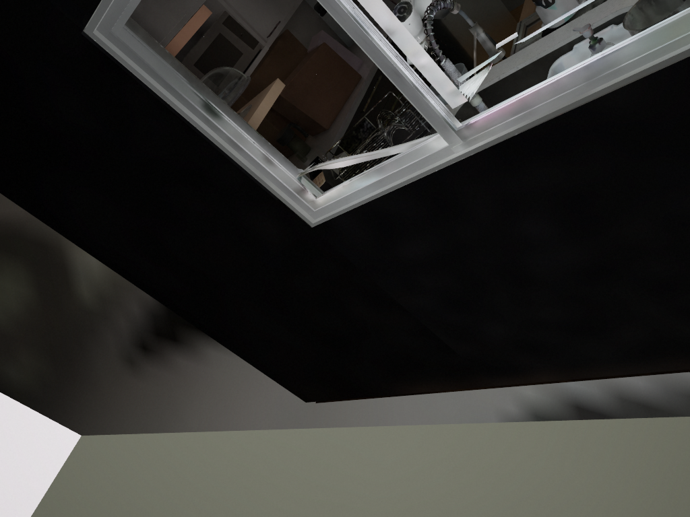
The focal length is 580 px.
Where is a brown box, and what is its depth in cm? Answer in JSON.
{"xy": [306, 103], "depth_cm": 315.6}
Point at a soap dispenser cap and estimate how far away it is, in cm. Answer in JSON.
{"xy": [599, 46], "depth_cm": 142.6}
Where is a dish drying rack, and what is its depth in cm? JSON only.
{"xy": [407, 126], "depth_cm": 224.7}
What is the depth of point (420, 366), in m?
2.540
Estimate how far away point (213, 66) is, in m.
3.051
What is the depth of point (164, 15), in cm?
291.7
